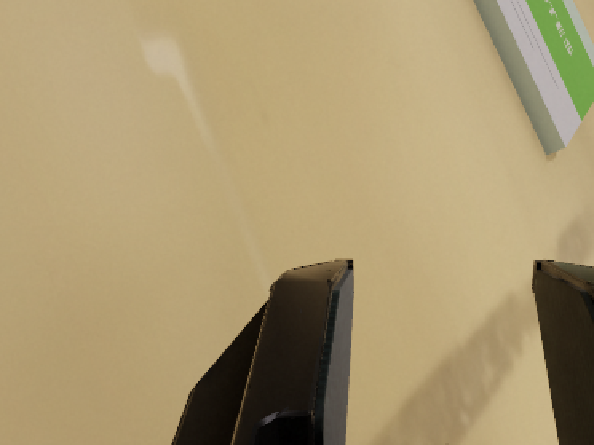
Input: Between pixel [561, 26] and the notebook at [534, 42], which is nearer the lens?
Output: That's the notebook at [534, 42].
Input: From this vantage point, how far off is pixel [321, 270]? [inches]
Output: Close to 4.6in.
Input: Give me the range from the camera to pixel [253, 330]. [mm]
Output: It's roughly 104mm from the lens.
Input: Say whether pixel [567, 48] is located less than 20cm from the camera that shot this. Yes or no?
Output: no
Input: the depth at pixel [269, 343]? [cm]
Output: Maybe 9.0cm.
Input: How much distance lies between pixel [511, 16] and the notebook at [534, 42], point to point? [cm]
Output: About 3.1cm apart.
